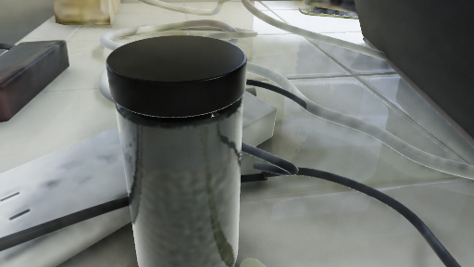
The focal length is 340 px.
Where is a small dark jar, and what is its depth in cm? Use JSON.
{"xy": [177, 77], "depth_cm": 9.2}
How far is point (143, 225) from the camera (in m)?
0.117
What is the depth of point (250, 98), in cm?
22.7
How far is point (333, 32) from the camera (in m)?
0.475
